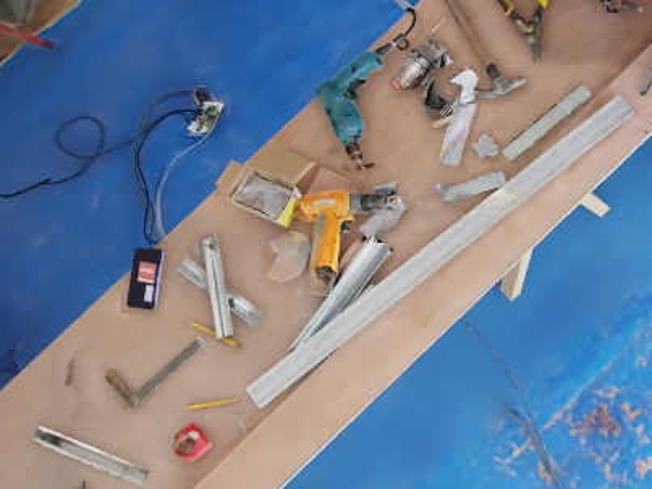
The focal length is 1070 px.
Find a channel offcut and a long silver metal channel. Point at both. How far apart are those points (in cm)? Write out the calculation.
Channel offcut: at (224, 316), depth ≈ 232.7 cm
Long silver metal channel: at (369, 303), depth ≈ 224.4 cm
Offset in the image plane ≈ 31.8 cm
Depth offset = 232.7 - 224.4 = 8.3 cm
Total distance = √(offset in the image plane² + depth offset²) = √(31.8² + 8.3²) = 32.9 cm
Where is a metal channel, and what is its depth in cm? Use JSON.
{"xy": [350, 282], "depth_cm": 230.6}
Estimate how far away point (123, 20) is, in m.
3.500
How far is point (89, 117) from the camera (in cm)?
339.5
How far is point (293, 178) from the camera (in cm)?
233.0
